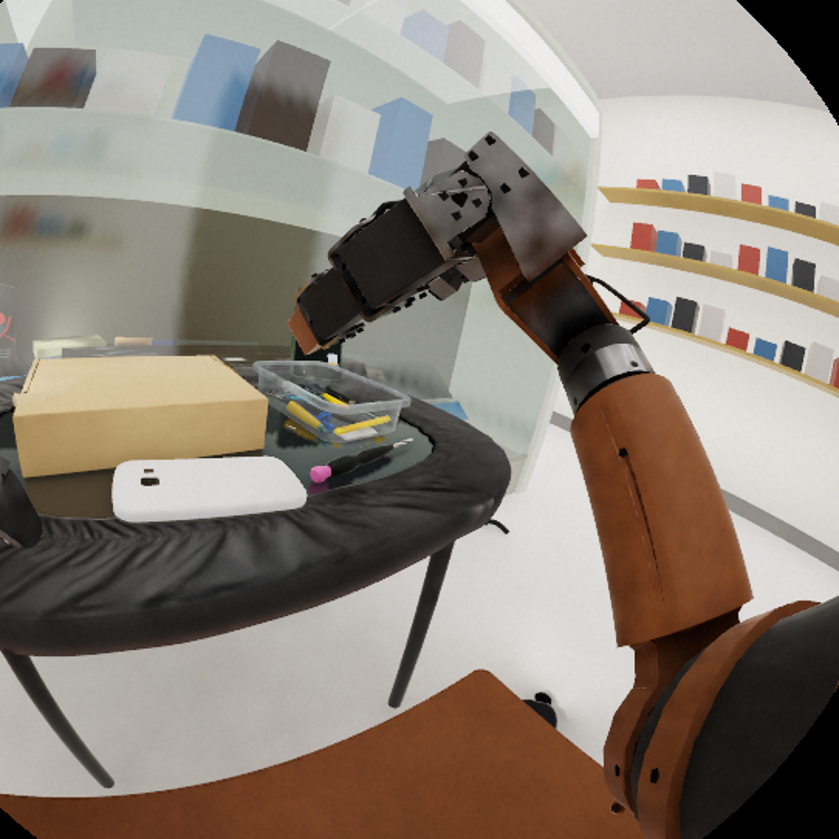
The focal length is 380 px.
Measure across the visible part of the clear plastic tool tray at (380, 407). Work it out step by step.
Physical size ≈ 16.0 cm
Opposite edges: (258, 374), (394, 429)
Size in the image = sqrt((394 - 258)^2 + (429 - 374)^2) = 147 px
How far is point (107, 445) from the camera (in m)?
0.212
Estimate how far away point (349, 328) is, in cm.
19.6
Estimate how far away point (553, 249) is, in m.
0.116
